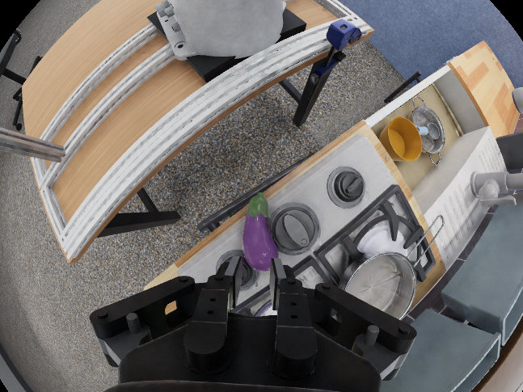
- Compute the distance between the fingertips and the silver pan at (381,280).
- 165 mm
- gripper to the orange bowl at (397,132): go left or go right?
- Right
- How far apart are the fingertips and the surface at (255,2)?
- 263 mm
- Compared with the jaws, is the stove knob near (301,230) on the left or the right?
- Right
- Suppose you drive the end effector forward by 30 mm. Would you still come up short of the purple eggplant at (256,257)? (yes/no)
- Yes
- For a straight-on approach to the tap lever, what lateral and vertical repositioning does the gripper need first?
- Right by 353 mm and up by 62 mm
- For alignment with the surface at (411,316), would you move the gripper left or right?
- Right
